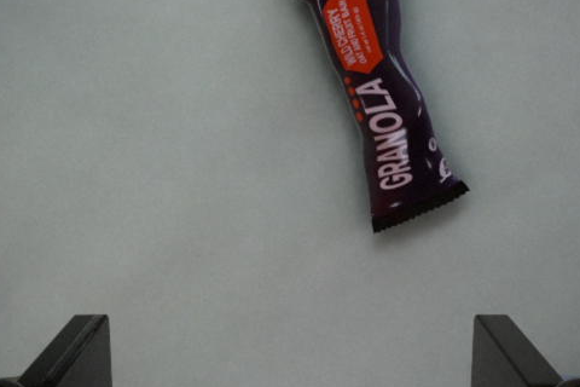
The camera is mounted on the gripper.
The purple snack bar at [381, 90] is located 19 cm from the end effector's fingertips.
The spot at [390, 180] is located 20 cm from the end effector's fingertips.
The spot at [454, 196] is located 21 cm from the end effector's fingertips.
